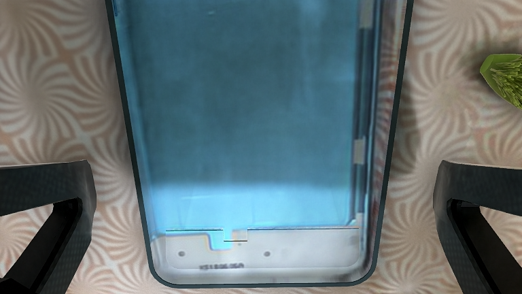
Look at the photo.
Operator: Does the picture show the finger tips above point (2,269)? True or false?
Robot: True.
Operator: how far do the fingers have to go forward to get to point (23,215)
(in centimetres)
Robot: 1.4
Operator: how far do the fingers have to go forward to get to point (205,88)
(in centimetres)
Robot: 1.2
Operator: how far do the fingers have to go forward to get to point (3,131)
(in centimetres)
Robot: 1.3
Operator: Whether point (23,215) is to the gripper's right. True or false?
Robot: False.
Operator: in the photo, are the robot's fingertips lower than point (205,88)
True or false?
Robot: True.
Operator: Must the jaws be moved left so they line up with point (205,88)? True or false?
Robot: True.
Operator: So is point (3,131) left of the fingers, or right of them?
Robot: left
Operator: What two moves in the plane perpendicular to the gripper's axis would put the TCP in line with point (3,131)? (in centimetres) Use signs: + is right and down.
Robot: (-7.8, -1.0)
